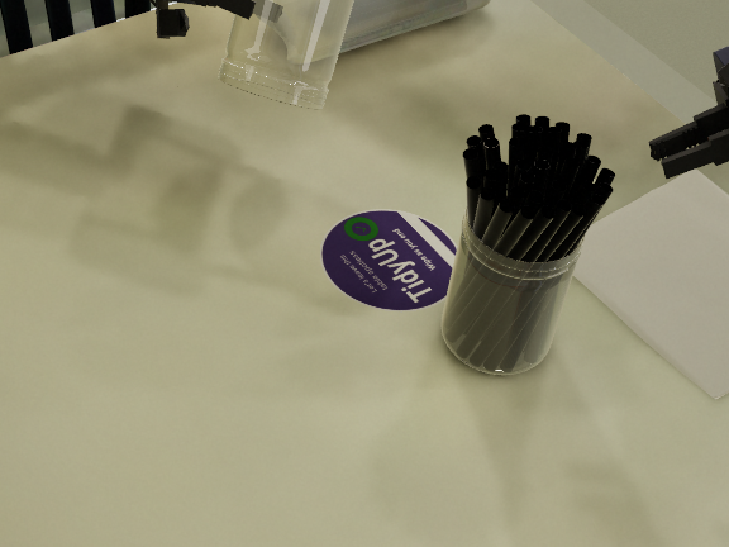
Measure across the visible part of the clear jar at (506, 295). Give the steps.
True span ≈ 9.2 cm
Edge pixels: (449, 283), (562, 308)
Span in pixels = sqrt((562 - 449)^2 + (308 - 283)^2) = 116 px
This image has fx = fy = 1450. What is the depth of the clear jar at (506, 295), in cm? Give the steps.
Distance = focal length * true span / span in pixels = 1450 * 9.2 / 116 = 115.0 cm
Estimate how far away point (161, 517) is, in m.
1.04
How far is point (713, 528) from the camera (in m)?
1.11
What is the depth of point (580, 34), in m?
2.85
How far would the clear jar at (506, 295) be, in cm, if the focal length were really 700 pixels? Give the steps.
Distance = focal length * true span / span in pixels = 700 * 9.2 / 116 = 55.5 cm
